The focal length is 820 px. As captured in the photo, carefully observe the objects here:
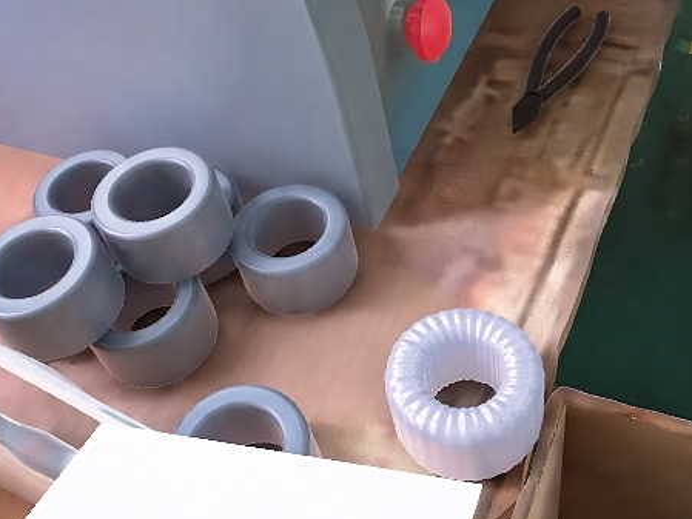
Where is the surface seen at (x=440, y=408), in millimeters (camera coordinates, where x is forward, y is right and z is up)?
(321, 37, -59)

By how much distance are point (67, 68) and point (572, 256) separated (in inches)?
11.29

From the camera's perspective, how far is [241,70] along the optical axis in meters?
0.39

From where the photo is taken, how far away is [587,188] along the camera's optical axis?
17.12 inches

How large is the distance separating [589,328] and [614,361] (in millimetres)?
65

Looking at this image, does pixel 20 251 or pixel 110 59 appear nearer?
pixel 20 251

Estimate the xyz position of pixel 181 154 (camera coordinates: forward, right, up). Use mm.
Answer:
(397, -80, 51)

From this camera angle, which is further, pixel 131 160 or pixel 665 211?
pixel 665 211

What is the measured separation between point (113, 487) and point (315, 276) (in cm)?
23.5

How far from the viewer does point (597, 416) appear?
35.2 centimetres

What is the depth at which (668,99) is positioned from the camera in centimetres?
150.4

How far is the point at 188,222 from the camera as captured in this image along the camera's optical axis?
1.213ft

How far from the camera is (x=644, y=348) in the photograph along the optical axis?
1187 millimetres

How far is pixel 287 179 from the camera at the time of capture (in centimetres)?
43.8

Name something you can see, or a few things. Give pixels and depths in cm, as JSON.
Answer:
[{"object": "dark wire cutters", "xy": [595, 39], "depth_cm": 49.8}, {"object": "white ribbed ring", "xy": [503, 358], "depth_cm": 33.3}]

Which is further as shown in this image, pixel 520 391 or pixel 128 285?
pixel 128 285

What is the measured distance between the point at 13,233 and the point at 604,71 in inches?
13.61

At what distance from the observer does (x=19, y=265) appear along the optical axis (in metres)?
0.39
